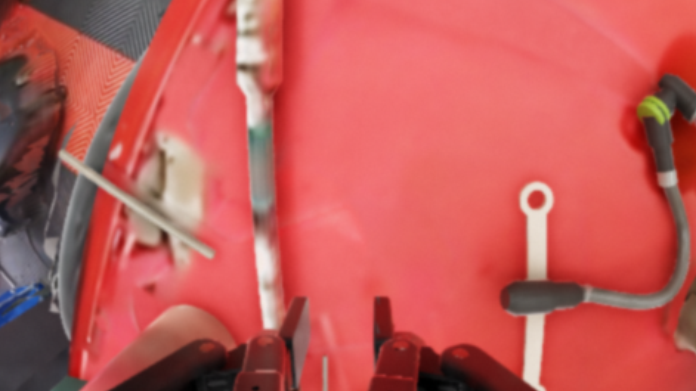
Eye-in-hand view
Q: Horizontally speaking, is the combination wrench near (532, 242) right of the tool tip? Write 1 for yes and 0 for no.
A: 1
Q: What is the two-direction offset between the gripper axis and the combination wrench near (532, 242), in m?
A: right: 0.100; up: 0.022
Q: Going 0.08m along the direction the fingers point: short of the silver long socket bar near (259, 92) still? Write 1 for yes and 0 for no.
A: 0
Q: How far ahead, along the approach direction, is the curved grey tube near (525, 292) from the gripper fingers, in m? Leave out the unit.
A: 0.021
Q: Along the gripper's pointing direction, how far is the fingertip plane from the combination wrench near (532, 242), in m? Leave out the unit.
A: 0.041
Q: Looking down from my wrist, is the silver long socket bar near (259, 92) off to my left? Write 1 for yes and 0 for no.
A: 1
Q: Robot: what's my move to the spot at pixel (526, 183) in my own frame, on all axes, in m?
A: right: 0.095; up: 0.053; forward: 0.044
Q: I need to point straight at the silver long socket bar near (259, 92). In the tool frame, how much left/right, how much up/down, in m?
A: left: 0.040; up: 0.098
